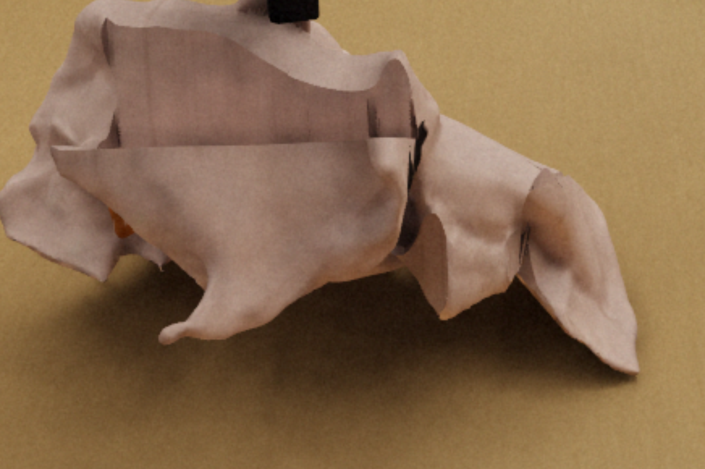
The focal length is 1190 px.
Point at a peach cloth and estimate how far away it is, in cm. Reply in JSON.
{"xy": [202, 186], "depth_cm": 45.2}
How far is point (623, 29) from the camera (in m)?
0.875
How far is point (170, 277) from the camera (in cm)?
63.5
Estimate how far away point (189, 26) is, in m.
0.493
